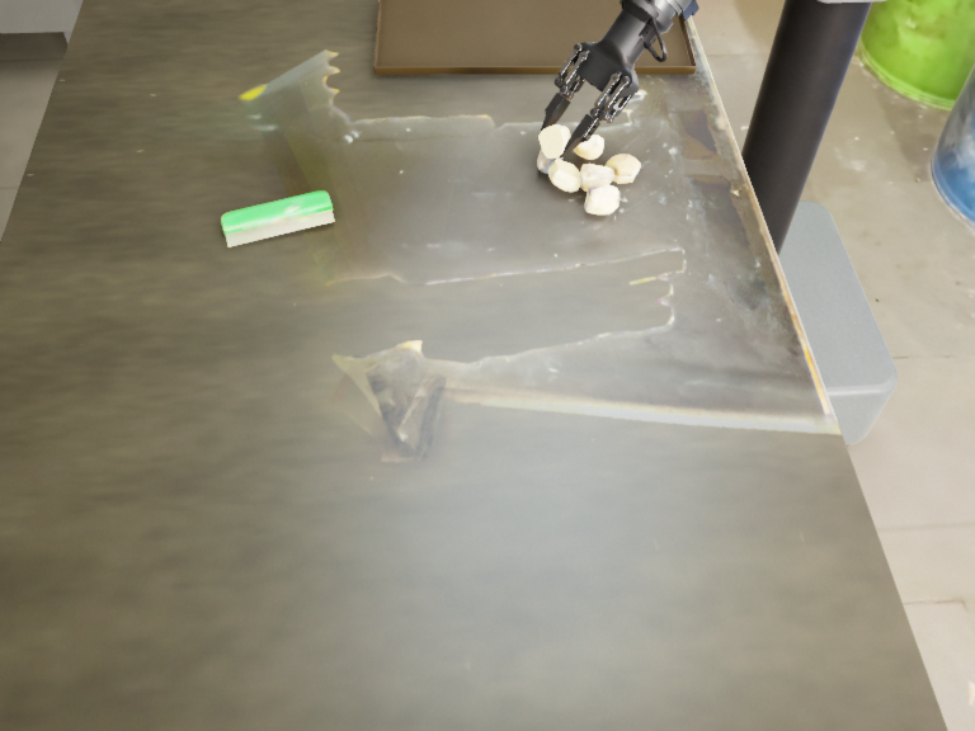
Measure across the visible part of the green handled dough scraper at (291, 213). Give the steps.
Real size ≈ 13.3 cm
Opposite edges: (223, 230), (332, 204)
Apparent size = √((332 − 223)² + (230 − 204)²) = 112 px
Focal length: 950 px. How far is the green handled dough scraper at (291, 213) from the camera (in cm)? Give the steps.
Distance = focal length × real size ÷ apparent size = 950 × 13.3 ÷ 112 = 112.8 cm
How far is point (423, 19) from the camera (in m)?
1.418
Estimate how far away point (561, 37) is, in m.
1.396
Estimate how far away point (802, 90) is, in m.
1.568
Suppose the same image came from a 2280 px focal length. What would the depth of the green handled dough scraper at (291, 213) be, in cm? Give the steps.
Distance = focal length × real size ÷ apparent size = 2280 × 13.3 ÷ 112 = 270.8 cm
